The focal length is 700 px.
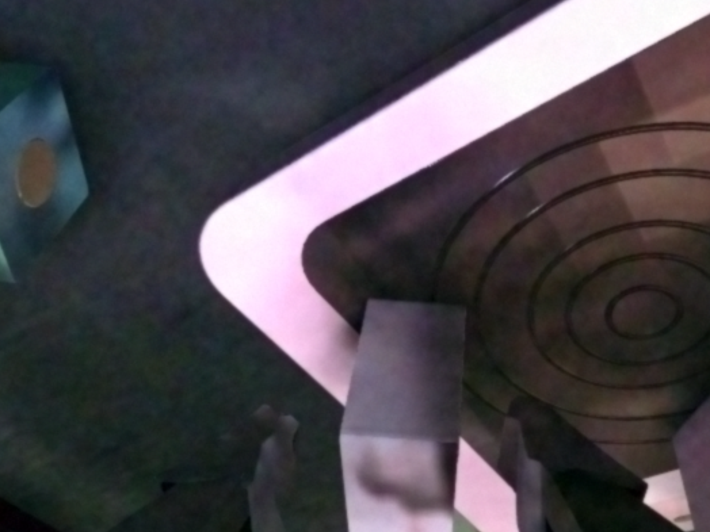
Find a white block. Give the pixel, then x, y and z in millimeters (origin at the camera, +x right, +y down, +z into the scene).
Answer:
[401,382], at (10, 22, 138)

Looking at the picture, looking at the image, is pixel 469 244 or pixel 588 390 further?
pixel 588 390

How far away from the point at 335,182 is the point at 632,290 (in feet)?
0.22

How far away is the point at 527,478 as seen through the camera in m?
0.12

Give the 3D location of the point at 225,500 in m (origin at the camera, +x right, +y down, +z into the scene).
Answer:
(-0.020, 0.037, 0.115)

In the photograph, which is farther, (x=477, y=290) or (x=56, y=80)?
(x=56, y=80)

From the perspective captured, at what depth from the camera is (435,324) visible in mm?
149

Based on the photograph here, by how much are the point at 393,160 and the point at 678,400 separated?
0.309 feet

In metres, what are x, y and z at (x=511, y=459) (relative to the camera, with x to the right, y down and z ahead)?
(0.031, 0.038, 0.137)

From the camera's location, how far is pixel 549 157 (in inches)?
5.05

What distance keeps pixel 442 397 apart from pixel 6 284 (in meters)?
0.15

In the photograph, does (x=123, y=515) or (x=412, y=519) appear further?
(x=123, y=515)

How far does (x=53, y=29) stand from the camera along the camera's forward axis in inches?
6.54

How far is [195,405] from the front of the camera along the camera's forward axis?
0.828 ft

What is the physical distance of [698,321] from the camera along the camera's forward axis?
149 mm

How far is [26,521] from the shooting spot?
12.79 inches

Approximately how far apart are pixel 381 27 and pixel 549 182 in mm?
53

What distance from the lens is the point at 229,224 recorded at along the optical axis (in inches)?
5.94
